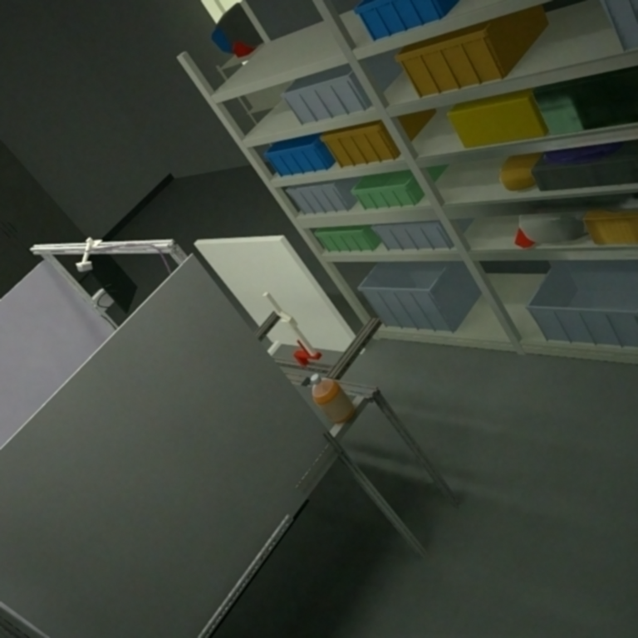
Which object, point (71,340) or point (197,462), has more distance to the camera? point (71,340)
Is point (71,411) more distant from the camera than 10 feet? True or false? false
If you stretched a string from point (10,532) straight to point (73,339), how long would it be? ~4.8 feet
Between point (71,340) and point (197,462), how far is it? ~4.2 feet
I need to know: is point (73,339) nearer the camera than point (222,409) is? True or false? false
From where this photo was taken, how far away is point (10,532)? ~7.1 feet
